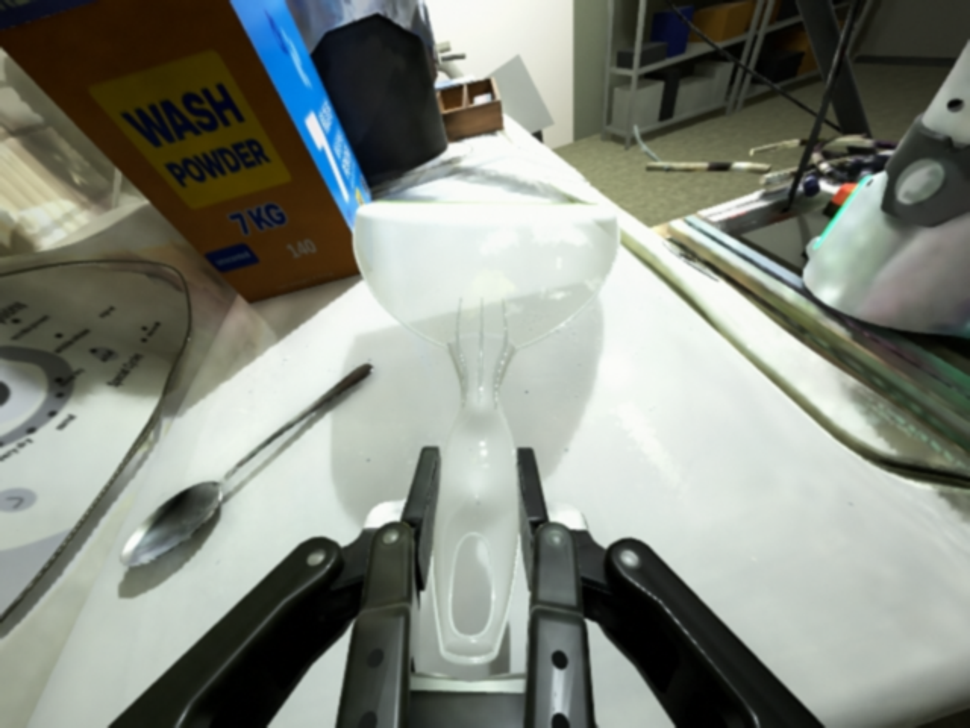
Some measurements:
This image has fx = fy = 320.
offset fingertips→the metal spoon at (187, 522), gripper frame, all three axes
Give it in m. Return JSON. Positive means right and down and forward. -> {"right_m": -0.194, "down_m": 0.088, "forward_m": 0.045}
